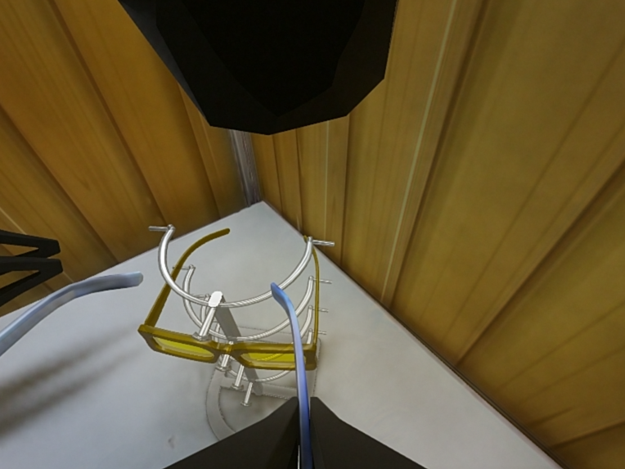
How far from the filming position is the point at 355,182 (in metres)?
0.376

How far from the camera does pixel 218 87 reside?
16 mm

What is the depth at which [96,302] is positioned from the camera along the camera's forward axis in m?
0.470

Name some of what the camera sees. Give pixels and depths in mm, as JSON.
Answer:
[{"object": "yellow glasses", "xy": [194, 349], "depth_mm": 232}, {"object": "display rack", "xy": [228, 330], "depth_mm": 221}, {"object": "blue framed sunglasses", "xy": [46, 304], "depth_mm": 128}]

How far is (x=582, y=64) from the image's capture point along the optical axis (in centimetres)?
16.4

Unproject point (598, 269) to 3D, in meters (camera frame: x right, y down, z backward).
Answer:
(0.209, 0.026, -0.203)

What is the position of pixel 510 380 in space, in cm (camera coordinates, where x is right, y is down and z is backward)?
(22.7, 16.6, -31.6)

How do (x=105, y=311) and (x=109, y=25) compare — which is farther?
(x=105, y=311)

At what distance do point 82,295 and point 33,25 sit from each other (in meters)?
0.440

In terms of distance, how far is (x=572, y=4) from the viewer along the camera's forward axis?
0.516 feet

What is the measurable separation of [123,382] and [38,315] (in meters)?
0.326

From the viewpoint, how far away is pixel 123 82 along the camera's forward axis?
0.440 m

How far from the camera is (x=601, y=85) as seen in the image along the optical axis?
6.37 inches

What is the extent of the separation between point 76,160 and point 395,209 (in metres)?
0.514

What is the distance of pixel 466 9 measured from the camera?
0.196m

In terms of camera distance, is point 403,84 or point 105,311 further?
point 105,311

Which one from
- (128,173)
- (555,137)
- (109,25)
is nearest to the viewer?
(555,137)

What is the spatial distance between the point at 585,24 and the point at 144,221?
0.668 metres
